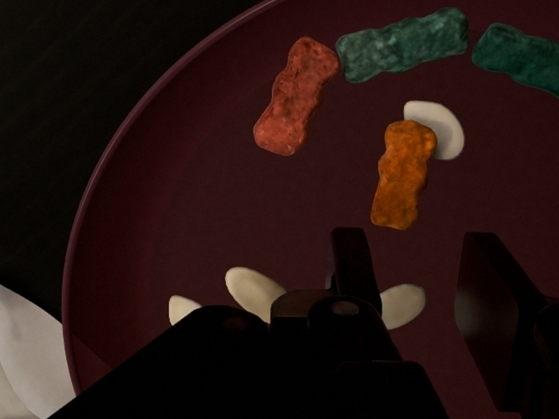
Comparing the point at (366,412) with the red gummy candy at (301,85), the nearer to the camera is the point at (366,412).
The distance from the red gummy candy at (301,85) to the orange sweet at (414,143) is 1.2 in.
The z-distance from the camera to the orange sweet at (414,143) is 7.1 in.
